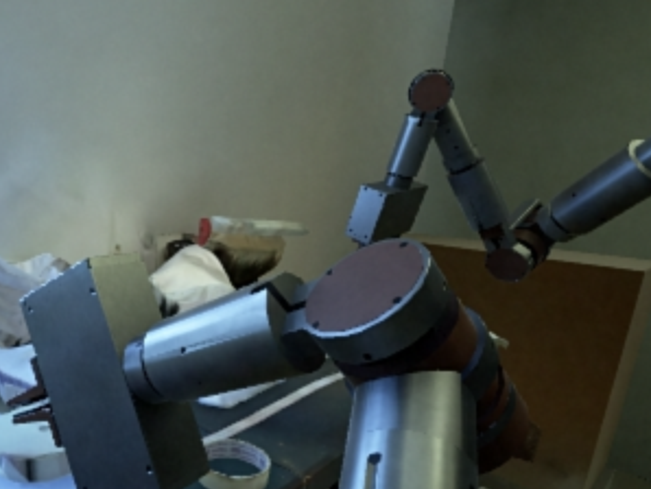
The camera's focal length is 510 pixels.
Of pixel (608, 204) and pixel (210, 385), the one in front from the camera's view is pixel (210, 385).
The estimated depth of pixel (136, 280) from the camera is 29.4 cm.
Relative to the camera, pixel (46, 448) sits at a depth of 43.6 cm.
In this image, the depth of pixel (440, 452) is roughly 18.1 cm.
